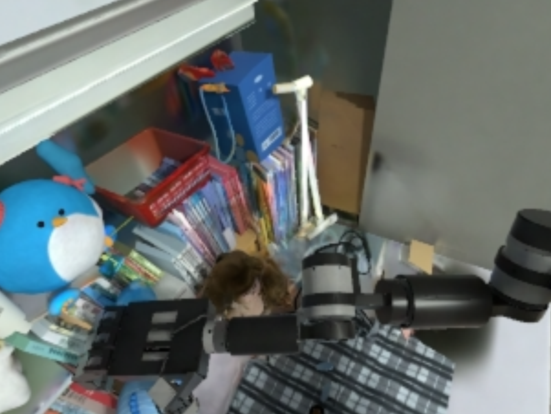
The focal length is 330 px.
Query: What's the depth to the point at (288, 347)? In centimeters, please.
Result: That's 38.1 cm.
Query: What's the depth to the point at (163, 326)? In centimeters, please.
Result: That's 42.4 cm.
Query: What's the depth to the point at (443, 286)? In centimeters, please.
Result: That's 40.2 cm.
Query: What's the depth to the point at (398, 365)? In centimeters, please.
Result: That's 68.0 cm.
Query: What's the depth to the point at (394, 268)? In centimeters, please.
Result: That's 87.5 cm.
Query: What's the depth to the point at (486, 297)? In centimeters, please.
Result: That's 39.8 cm.
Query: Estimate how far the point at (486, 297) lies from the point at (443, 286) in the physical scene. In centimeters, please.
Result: Roughly 5.5 cm.
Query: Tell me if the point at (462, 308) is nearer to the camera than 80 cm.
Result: yes
